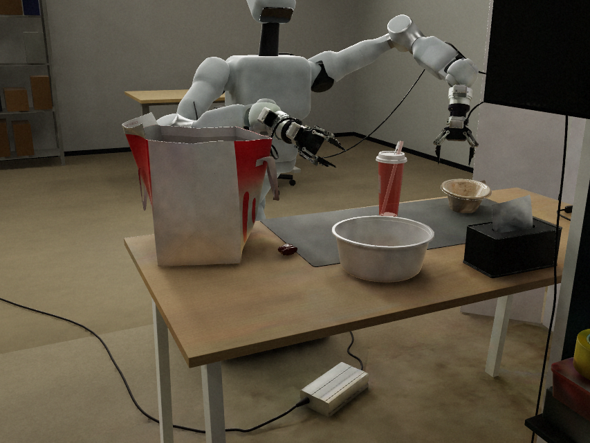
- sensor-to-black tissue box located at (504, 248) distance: 1.34 m
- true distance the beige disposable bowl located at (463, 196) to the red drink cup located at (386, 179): 0.24 m
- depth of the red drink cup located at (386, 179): 1.75 m
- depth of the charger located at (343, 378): 2.18 m
